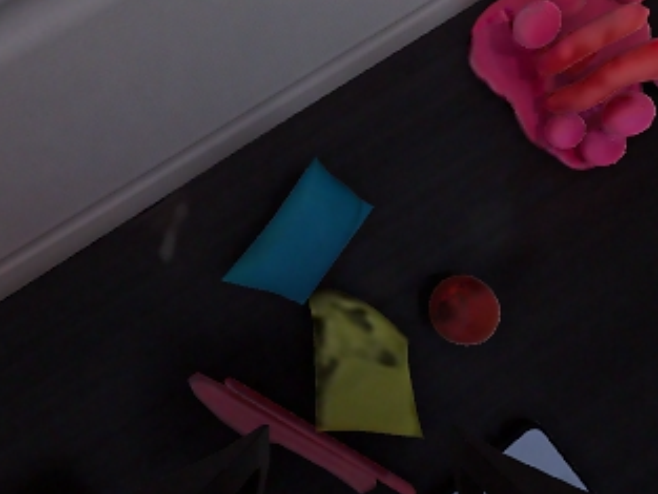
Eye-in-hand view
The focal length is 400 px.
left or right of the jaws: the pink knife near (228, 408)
Left.
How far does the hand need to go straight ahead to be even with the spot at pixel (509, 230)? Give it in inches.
2.6 in.
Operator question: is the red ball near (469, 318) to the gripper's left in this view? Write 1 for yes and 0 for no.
0
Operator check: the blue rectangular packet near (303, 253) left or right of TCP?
Left.
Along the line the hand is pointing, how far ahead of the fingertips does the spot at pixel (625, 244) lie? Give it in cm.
6.6 cm.
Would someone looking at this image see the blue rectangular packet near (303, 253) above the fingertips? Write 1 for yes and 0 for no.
1.
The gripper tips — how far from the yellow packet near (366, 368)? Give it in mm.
37 mm.
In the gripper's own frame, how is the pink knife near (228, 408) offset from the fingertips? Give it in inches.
2.6 in to the left; 0.7 in down; 1.9 in forward.
